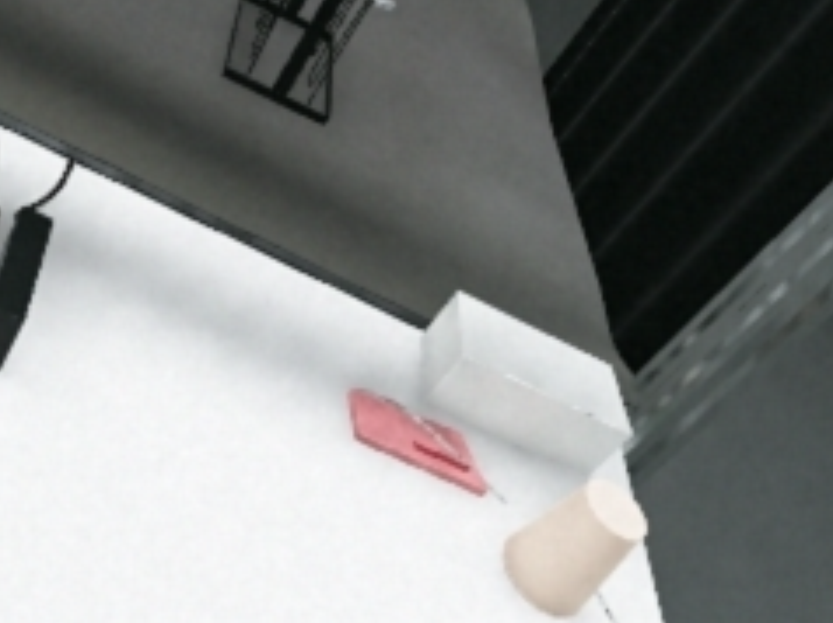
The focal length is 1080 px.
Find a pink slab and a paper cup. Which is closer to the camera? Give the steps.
Pink slab: pixel (411, 439), depth: about 87.9 cm
Paper cup: pixel (600, 540), depth: about 78.4 cm
Compare the depths: 78.4 < 87.9
Closer: paper cup
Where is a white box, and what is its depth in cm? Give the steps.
Pixel: (561, 400)
Opposite edges: (421, 336), (629, 437)
Size in the image = sqrt((629 - 421)^2 + (437 - 336)^2) = 231 px
Actual size: about 20.1 cm
Depth = focal length * actual size / size in the image = 1080 * 20.1 / 231 = 94.0 cm
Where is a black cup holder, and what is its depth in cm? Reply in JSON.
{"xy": [285, 85], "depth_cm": 118.5}
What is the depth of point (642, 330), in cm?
123.3
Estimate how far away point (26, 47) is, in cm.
103.0
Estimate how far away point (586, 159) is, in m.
1.602
